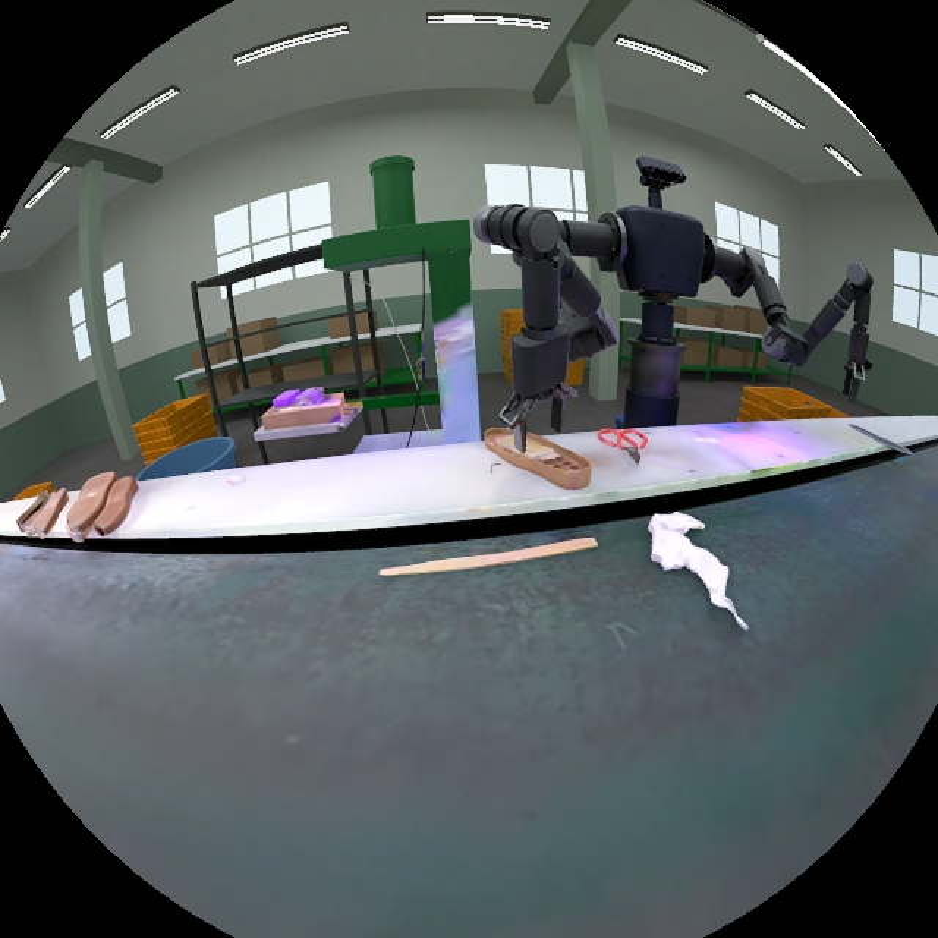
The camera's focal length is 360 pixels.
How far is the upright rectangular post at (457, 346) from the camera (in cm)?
79.9
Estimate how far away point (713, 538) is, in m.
0.47
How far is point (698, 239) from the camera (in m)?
0.72
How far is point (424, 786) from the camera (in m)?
0.22
